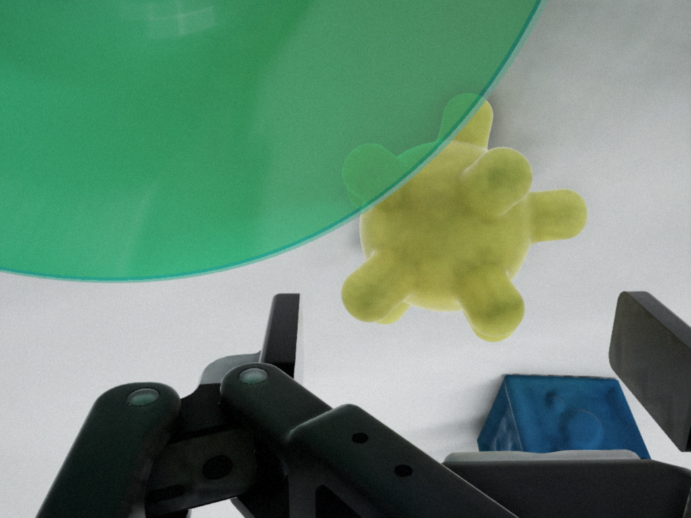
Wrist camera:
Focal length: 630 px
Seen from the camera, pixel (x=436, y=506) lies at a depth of 7.7 centimetres.
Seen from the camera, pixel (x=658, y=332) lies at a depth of 14.0 centimetres.
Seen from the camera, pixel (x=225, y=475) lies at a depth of 11.2 centimetres.
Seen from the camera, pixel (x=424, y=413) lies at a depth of 30.4 centimetres.
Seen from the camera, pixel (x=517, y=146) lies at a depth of 20.5 centimetres.
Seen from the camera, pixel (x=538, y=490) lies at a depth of 9.0 centimetres.
